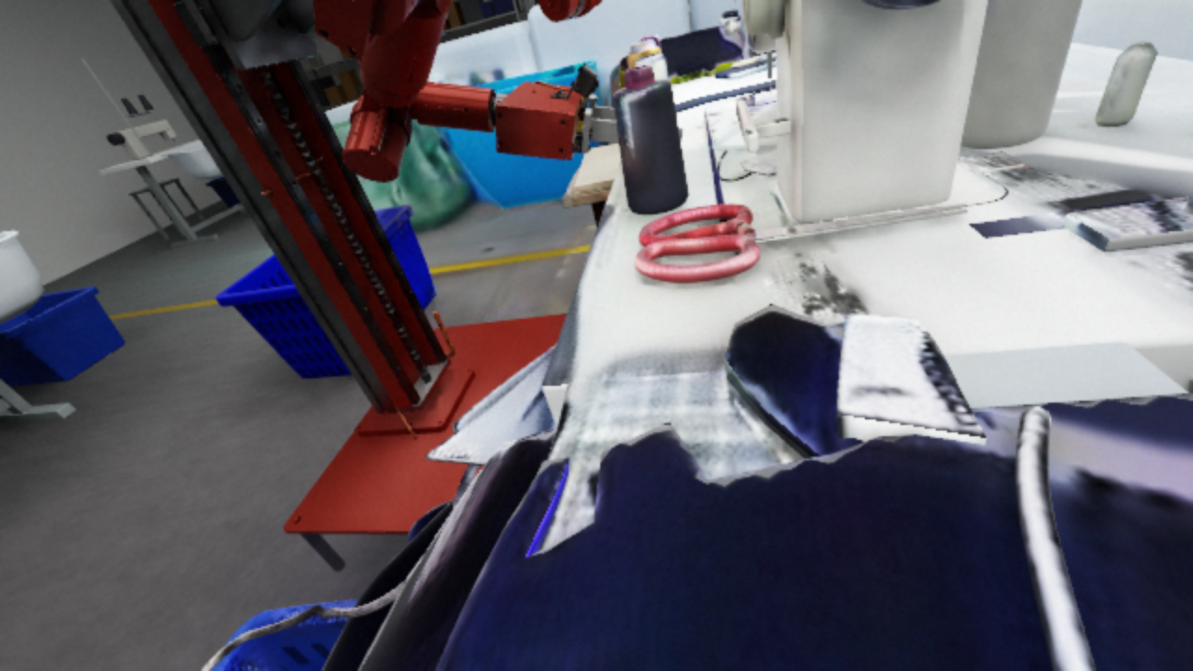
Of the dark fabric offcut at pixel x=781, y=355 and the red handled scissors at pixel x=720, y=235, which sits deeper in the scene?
The red handled scissors.
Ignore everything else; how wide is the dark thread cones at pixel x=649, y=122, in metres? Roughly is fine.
0.05 m.
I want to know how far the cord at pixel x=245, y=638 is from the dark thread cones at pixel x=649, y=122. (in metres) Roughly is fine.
0.45 m.
